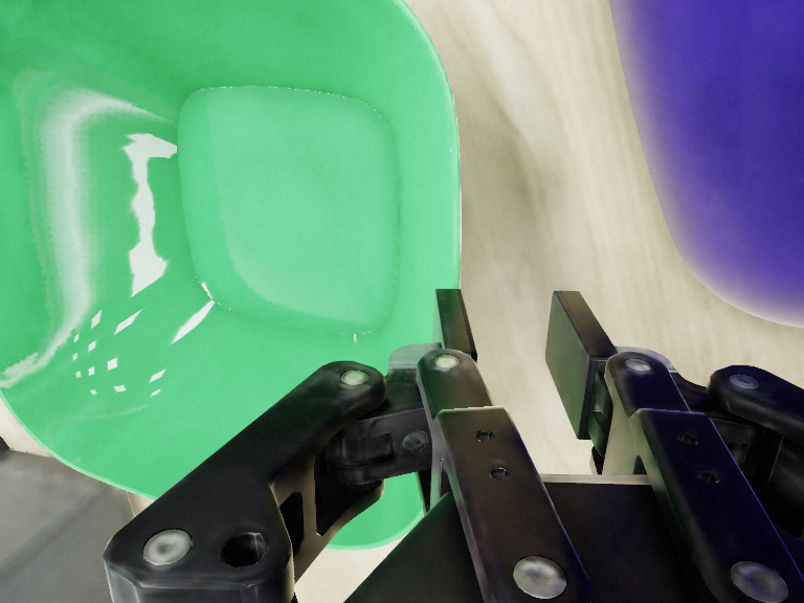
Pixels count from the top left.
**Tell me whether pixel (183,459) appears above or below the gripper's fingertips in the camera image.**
below

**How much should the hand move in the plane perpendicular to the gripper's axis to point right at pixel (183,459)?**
4.6 inches left and 3.7 inches down

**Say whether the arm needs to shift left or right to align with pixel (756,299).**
right

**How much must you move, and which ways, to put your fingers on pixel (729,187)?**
2.4 inches right, 1.3 inches up and 0.5 inches forward

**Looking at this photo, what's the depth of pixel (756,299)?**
~7.6 inches

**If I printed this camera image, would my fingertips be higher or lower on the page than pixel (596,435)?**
higher

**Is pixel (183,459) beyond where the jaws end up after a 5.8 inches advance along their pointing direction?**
no

